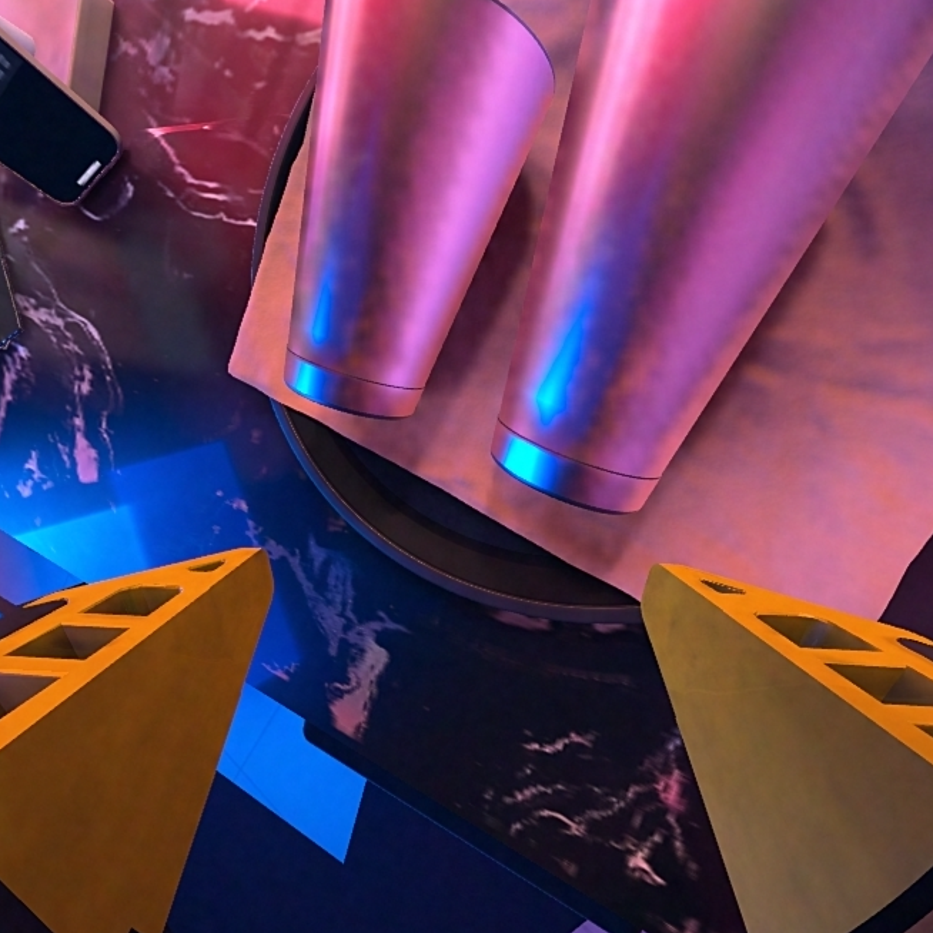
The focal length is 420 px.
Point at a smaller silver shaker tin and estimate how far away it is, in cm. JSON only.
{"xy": [434, 117], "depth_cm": 13.0}
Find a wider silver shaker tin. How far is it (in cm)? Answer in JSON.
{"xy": [709, 102], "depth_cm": 9.8}
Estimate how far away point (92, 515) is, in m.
0.320
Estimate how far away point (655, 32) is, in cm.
10.3
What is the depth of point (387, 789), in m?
0.607
